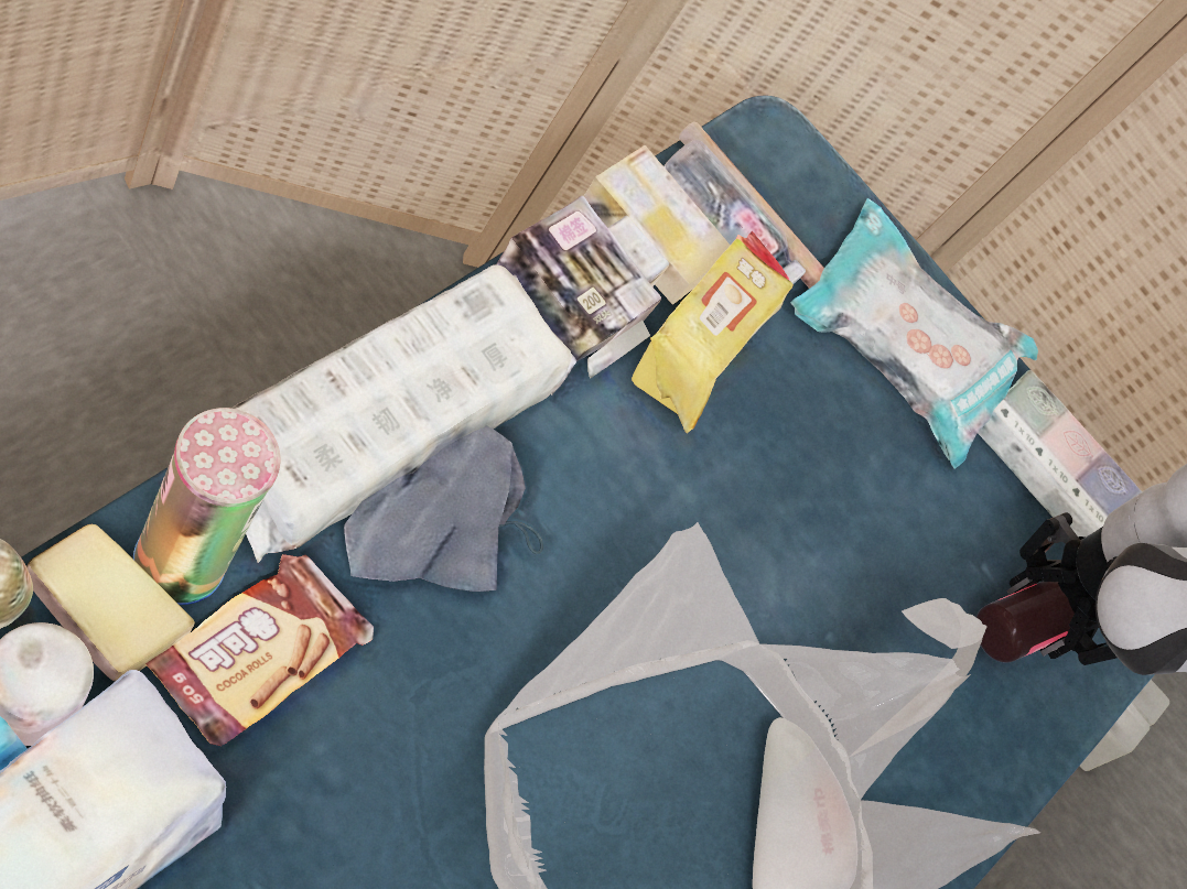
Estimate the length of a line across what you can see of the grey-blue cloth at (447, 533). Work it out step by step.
Physical size ≈ 11.8 cm
Edges: (408, 473), (484, 590)
Size in the image = sqrt((484 - 408)^2 + (590 - 473)^2) = 140 px
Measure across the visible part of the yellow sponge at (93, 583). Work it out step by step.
Physical size ≈ 11.5 cm
Edges: (57, 541), (156, 655)
Size in the image = sqrt((156 - 57)^2 + (655 - 541)^2) = 151 px
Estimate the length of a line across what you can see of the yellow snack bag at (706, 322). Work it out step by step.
Physical size ≈ 6.9 cm
Edges: (680, 303), (741, 348)
Size in the image = sqrt((741 - 680)^2 + (348 - 303)^2) = 76 px
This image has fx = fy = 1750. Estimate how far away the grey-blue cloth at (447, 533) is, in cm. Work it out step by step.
Distance = focal length * physical size / size in the image = 1750 * 11.8 / 140 = 147.5 cm
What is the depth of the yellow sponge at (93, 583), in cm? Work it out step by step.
Distance = focal length * physical size / size in the image = 1750 * 11.5 / 151 = 133.3 cm
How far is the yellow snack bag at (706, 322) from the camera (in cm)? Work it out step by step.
Distance = focal length * physical size / size in the image = 1750 * 6.9 / 76 = 158.9 cm
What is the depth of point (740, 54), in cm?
213.3
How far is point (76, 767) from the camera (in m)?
1.22
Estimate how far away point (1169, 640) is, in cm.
130.5
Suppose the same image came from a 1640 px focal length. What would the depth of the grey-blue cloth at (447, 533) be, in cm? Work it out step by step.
Distance = focal length * physical size / size in the image = 1640 * 11.8 / 140 = 138.2 cm
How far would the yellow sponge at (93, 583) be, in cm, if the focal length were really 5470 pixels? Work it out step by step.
Distance = focal length * physical size / size in the image = 5470 * 11.5 / 151 = 416.6 cm
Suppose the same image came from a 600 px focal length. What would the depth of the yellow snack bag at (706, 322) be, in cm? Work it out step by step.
Distance = focal length * physical size / size in the image = 600 * 6.9 / 76 = 54.5 cm
